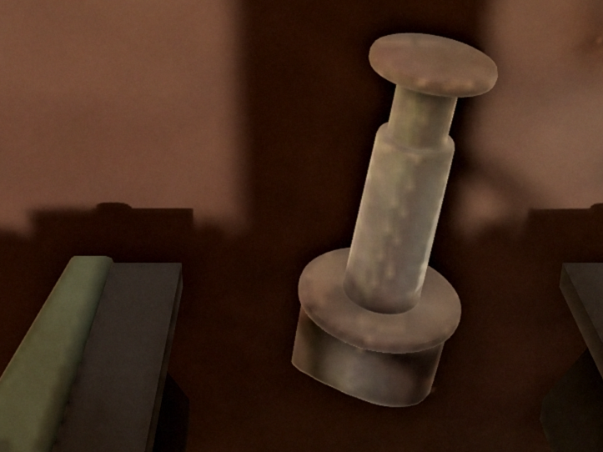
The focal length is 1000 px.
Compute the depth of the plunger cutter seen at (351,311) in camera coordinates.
Looks like 11.6 cm.
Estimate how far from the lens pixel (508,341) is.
Roughly 13.9 cm from the viewpoint.
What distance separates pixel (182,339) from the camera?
I'd estimate 13.8 cm.
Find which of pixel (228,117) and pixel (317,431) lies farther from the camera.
Pixel (317,431) is the more distant one.
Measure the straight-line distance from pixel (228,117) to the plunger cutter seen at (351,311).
approx 2.7 cm
